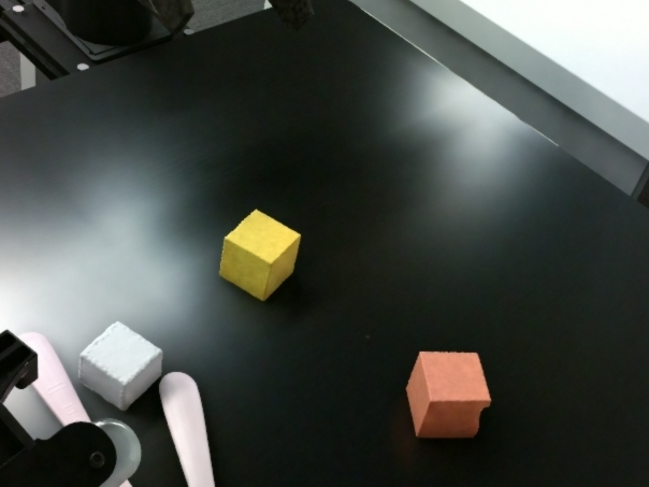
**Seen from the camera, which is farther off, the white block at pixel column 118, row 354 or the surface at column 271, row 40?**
The surface at column 271, row 40

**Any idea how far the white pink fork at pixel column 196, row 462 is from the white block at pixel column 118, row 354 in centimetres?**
Roughly 7 centimeters

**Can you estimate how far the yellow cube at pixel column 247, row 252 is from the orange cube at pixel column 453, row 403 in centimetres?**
Roughly 16 centimeters

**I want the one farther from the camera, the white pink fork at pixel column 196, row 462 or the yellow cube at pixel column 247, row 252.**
The yellow cube

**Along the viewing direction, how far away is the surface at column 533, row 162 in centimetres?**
Roughly 78 centimeters

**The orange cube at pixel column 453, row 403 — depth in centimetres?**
Roughly 55 centimeters

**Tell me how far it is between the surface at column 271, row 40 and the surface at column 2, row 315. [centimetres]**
Roughly 37 centimeters

